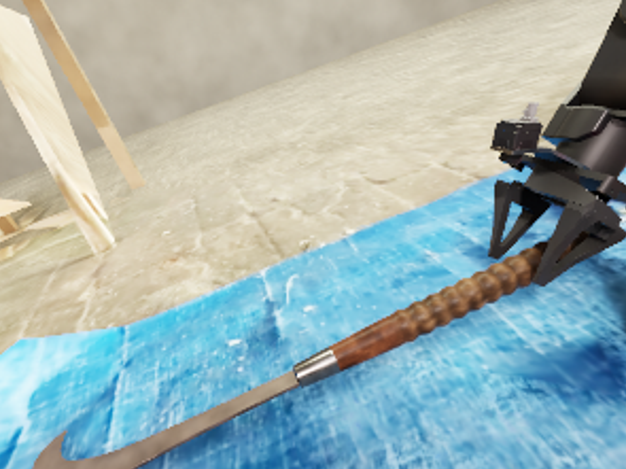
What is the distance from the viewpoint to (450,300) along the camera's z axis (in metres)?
0.365

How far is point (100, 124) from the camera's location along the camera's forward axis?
4.061 feet

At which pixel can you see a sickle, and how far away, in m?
[378, 338], 0.351 m

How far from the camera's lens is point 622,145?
0.335 metres

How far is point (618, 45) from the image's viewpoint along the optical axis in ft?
1.129

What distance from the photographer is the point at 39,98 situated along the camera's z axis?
1.114 meters

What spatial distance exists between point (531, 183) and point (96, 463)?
0.473 meters

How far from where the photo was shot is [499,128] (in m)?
0.329

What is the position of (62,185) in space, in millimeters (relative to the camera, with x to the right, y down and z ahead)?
(-595, -103, 915)

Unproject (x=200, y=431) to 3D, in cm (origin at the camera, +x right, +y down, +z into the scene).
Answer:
(-10.2, 18.0, 32.6)

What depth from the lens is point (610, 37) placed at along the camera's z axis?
1.155 feet

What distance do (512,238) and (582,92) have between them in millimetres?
142

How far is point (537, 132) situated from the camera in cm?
31.9
